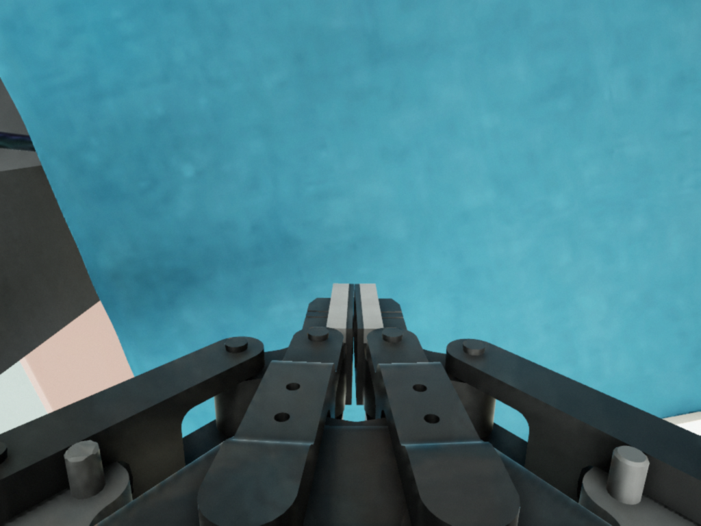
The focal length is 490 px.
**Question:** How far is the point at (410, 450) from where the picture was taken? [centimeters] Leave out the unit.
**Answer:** 6.7

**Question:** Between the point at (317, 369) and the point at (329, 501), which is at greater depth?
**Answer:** point at (317, 369)

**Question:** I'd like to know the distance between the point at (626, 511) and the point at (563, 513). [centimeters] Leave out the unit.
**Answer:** 1.7

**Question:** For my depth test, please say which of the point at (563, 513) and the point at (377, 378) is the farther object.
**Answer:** point at (377, 378)

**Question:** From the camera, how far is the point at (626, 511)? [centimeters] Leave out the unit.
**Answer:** 7.6

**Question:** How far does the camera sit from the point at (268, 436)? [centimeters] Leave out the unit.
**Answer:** 7.3

